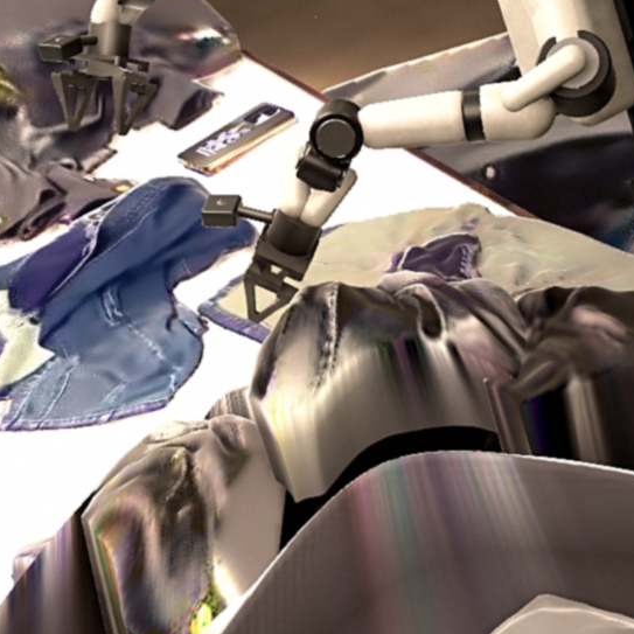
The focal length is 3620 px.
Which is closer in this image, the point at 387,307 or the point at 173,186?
the point at 387,307

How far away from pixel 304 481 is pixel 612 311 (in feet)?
1.268

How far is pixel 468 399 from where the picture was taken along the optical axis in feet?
12.730

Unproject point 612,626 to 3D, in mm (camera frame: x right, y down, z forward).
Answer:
(286, 300, 3505)

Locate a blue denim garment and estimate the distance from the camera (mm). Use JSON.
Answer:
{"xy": [119, 270], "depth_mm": 4734}

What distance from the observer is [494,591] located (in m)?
3.605

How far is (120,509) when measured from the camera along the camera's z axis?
379.9 centimetres

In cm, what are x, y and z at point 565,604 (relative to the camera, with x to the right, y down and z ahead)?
(24.6, 28.4, 358.3)

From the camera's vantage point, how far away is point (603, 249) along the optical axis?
4.458 m

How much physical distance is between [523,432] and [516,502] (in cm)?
18.6

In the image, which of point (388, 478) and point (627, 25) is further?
point (627, 25)

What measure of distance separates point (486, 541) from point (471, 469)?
0.074m

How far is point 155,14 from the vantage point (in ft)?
17.598

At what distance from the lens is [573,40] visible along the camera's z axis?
4.171 meters

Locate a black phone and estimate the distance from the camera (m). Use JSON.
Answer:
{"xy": [257, 125], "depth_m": 5.042}

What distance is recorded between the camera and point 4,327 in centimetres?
473.2

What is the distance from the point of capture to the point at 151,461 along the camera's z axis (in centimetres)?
389.1

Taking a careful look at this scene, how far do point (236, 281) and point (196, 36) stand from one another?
0.732 m

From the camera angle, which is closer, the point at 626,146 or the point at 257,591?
the point at 257,591
